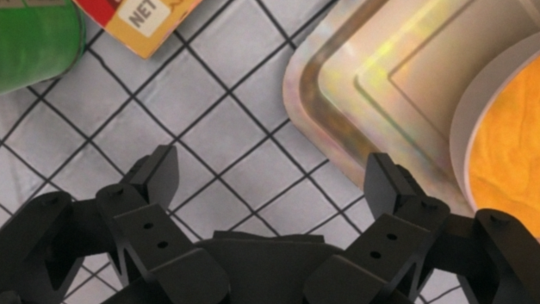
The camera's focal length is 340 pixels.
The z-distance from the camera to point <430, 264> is 111 mm.
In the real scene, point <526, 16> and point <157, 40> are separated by 197 mm, point to point.
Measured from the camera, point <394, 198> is 118 mm away.
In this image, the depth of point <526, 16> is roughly 184 mm.
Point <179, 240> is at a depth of 82 mm.
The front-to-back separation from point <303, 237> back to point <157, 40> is 78 mm.
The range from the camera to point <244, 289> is 77 mm.
